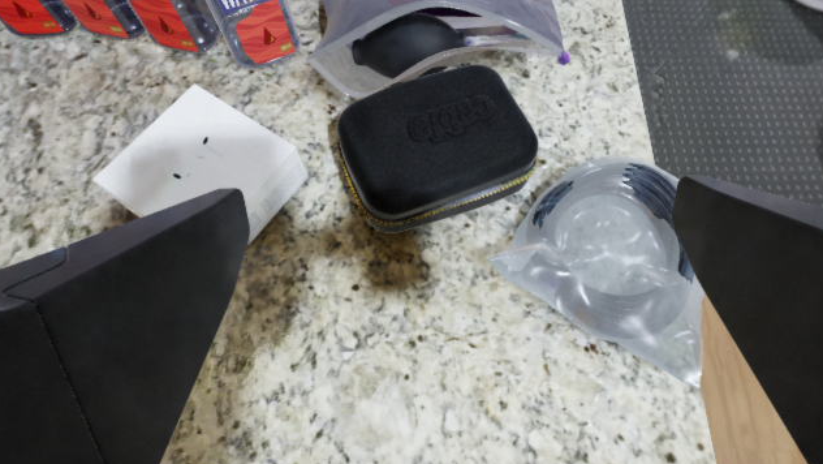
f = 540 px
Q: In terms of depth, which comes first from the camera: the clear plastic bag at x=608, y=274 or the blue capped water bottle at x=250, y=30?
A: the clear plastic bag
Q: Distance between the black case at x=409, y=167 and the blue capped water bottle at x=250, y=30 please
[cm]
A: 18.2 cm
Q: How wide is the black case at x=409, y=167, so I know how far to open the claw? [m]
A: 0.135 m
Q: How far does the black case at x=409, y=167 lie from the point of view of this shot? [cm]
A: 36.7 cm
